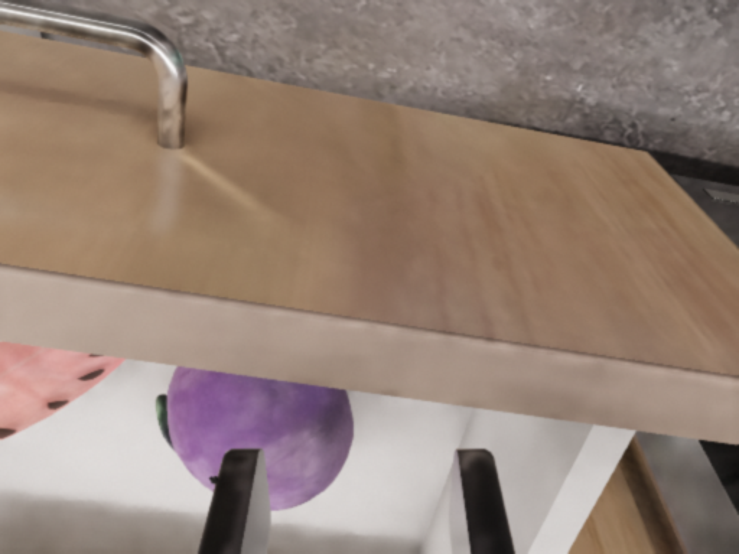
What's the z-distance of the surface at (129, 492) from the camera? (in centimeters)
approx. 34.6 cm
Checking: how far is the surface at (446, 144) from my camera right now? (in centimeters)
approx. 23.6 cm
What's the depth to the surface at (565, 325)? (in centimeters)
approx. 15.1 cm
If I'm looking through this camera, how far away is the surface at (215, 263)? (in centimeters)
approx. 14.5 cm
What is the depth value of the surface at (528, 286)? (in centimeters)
approx. 16.3 cm
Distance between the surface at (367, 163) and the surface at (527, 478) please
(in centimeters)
approx. 12.3 cm
